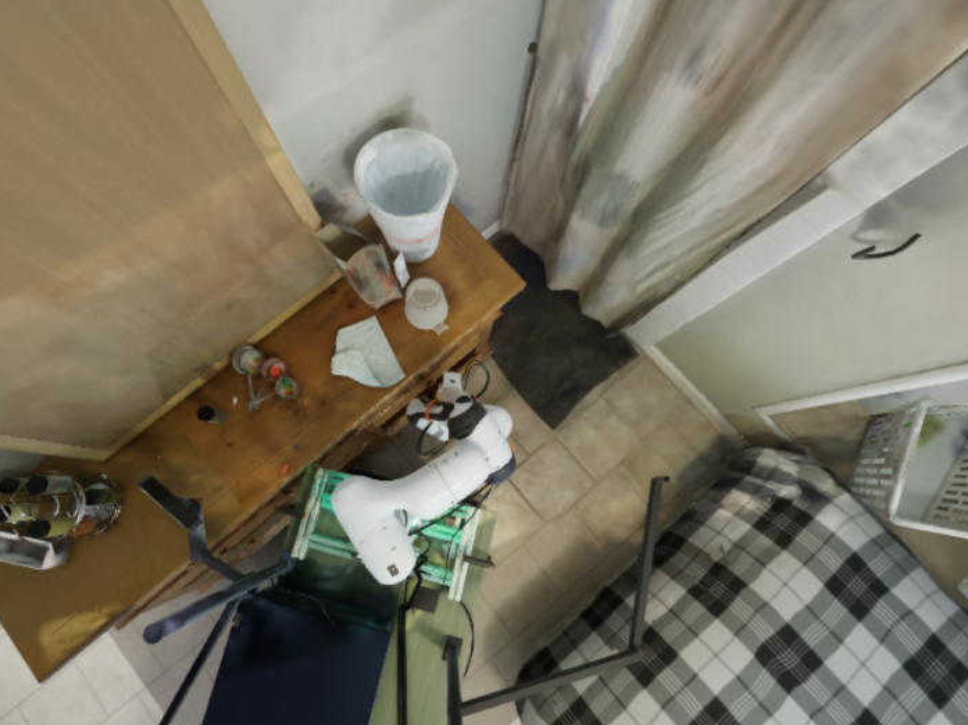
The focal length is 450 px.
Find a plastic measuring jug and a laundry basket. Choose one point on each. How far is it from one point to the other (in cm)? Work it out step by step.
Plastic measuring jug: pixel (421, 293), depth ≈ 127.5 cm
Laundry basket: pixel (899, 489), depth ≈ 155.8 cm
Difference across the image ≈ 172.8 cm
Depth difference = 155.8 - 127.5 = 28.3 cm
Total distance = √(difference across the image² + depth difference²) = √(172.8² + 28.3²) = 175.1 cm
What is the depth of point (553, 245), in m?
2.01
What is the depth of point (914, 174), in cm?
94.6
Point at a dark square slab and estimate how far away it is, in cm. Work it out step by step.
Position in the image: (286, 714)
Edge pixels: (219, 667), (371, 711)
Span in pixels = √((371 - 219)² + (711 - 667)²) = 158 px
Real span ≈ 40.0 cm
Depth = focal length · real span / span in pixels = 450 · 40.0 / 158 = 113.9 cm
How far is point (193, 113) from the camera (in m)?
0.77
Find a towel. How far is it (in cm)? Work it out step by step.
Position in the image: (371, 353)
Edge pixels: (345, 328), (374, 386)
Span in pixels = √((374 - 345)² + (386 - 328)²) = 65 px
Real span ≈ 20.0 cm
Depth = focal length · real span / span in pixels = 450 · 20.0 / 65 = 138.5 cm
